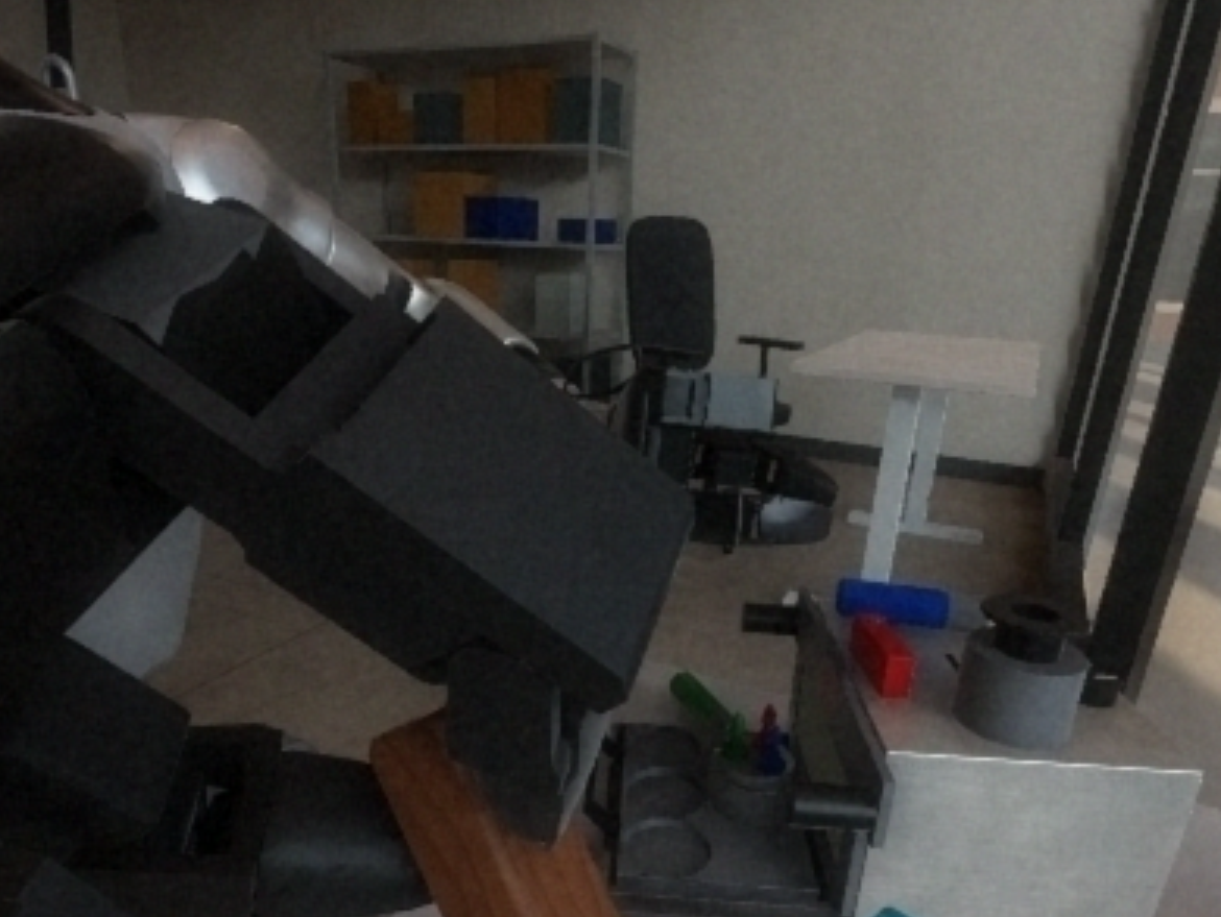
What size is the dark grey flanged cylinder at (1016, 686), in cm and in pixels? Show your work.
Actual size ≈ 6.4 cm
Endpoints: (1000, 744), (1042, 598)
Size in the image = √((1042 - 1000)² + (744 - 598)²) = 152 px
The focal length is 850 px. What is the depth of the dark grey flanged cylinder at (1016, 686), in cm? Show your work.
Depth = focal length · actual size / size in the image = 850 · 6.4 / 152 = 35.8 cm
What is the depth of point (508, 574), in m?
0.074
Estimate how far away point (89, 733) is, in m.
0.110
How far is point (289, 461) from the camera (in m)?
0.073
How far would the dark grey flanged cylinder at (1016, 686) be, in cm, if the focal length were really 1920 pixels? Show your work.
Depth = focal length · actual size / size in the image = 1920 · 6.4 / 152 = 80.8 cm
